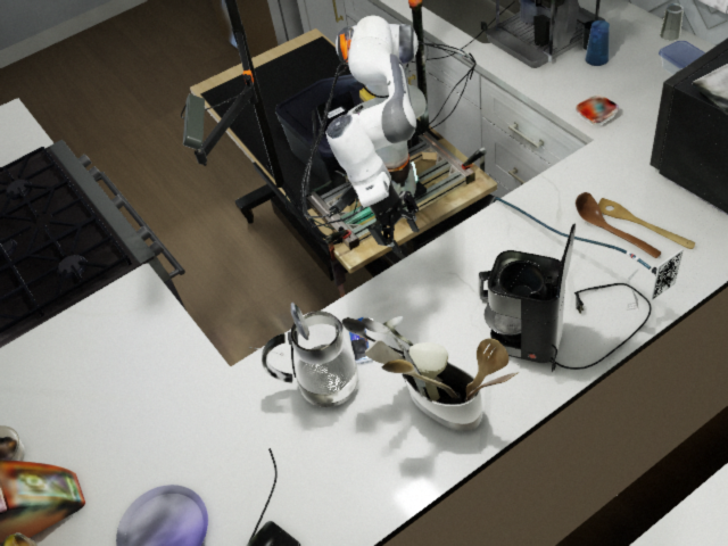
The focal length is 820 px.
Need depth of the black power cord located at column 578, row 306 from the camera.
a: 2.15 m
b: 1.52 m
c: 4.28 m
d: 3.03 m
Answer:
a
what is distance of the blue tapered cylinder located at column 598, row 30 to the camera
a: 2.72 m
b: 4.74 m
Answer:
a
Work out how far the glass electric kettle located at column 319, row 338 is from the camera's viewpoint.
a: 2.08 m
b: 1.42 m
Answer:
a
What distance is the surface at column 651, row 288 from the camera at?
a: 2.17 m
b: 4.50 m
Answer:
a
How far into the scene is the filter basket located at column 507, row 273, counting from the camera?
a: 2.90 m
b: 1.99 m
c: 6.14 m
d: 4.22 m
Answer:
b
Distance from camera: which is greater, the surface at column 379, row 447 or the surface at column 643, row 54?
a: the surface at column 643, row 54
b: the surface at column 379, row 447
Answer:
a
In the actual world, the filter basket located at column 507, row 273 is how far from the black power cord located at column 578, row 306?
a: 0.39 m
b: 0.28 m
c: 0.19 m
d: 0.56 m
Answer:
b
